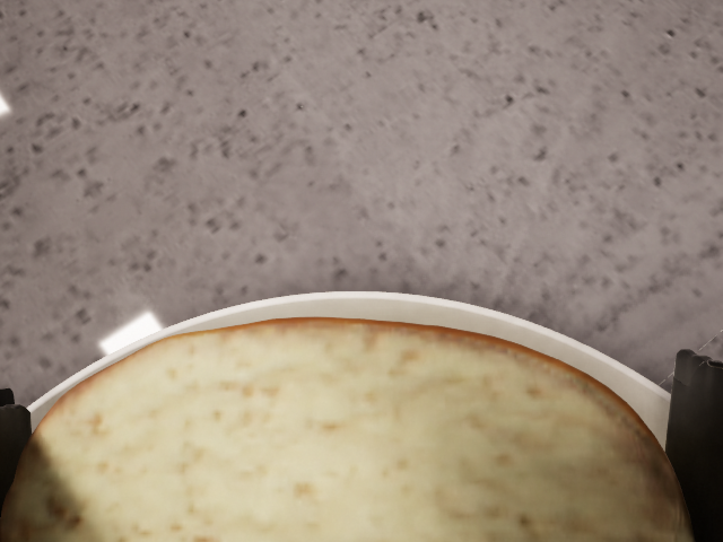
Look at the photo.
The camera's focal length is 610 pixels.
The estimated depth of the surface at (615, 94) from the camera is 6 inches.
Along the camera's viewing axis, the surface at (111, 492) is 3 inches out.
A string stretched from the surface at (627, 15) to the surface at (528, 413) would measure 5 inches.
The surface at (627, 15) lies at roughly 6 inches from the camera.
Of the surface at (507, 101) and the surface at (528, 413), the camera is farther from the surface at (507, 101).
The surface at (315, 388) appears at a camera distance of 4 inches.
